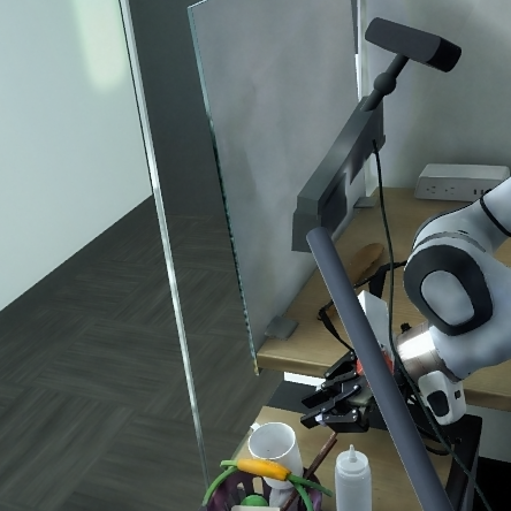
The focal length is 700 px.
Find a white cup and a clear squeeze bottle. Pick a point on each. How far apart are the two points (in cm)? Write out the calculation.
White cup: pixel (272, 441), depth: about 110.9 cm
Clear squeeze bottle: pixel (359, 493), depth: about 99.7 cm
Difference in the image plane: about 12.1 cm
Depth difference = 110.9 - 99.7 = 11.2 cm
Distance = sqrt(difference in the image plane^2 + depth difference^2) = sqrt(12.1^2 + 11.2^2) = 16.5 cm
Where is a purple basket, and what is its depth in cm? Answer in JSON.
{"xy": [214, 494], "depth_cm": 108.1}
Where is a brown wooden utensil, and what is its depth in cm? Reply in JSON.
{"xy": [360, 258], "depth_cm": 136.2}
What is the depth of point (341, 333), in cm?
117.4
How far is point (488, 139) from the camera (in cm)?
153.4
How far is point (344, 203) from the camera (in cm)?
78.9
